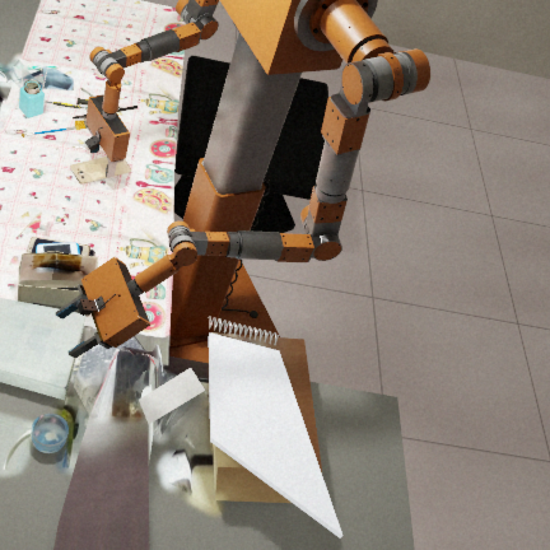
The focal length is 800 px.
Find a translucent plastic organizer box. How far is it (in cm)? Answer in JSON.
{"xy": [10, 348], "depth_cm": 173.2}
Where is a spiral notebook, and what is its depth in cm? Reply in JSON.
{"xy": [253, 388], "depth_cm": 170.2}
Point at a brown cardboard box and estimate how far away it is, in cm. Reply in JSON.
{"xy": [299, 373], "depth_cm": 177.0}
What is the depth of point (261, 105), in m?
1.795
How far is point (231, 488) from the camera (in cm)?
163.4
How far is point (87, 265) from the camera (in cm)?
189.8
